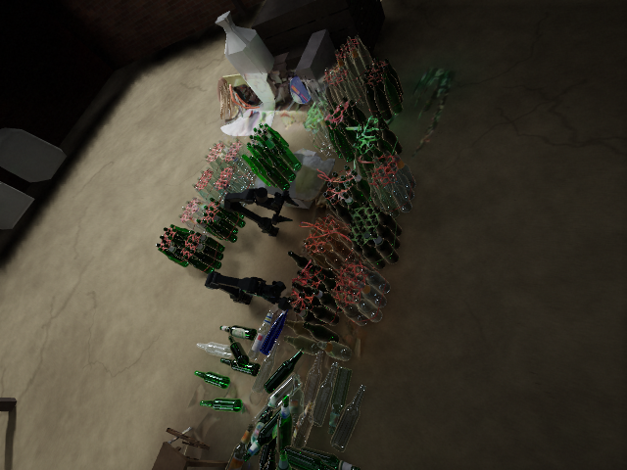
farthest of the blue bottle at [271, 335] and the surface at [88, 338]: the surface at [88, 338]
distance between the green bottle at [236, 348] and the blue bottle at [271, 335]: 0.21 metres
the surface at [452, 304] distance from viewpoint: 1.30 metres
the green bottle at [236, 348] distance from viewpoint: 1.61 metres
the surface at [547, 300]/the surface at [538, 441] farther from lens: the surface at [547, 300]
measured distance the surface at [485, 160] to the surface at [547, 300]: 0.73 metres
